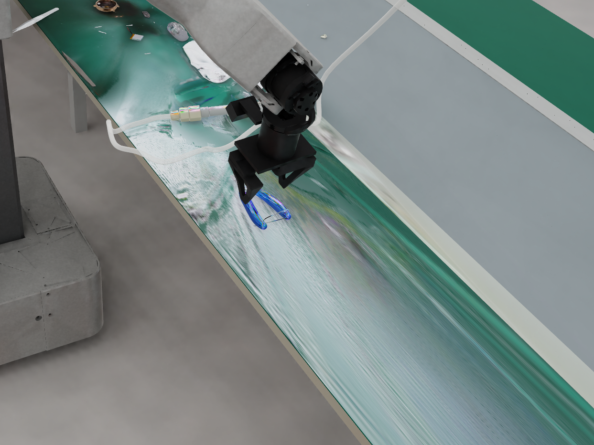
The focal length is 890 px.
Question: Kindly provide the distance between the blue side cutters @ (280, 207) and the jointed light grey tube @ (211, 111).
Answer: 0.3 m

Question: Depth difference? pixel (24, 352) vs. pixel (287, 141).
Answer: 0.8 m

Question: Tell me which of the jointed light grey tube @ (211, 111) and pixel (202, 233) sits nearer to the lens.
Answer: Pixel (202, 233)

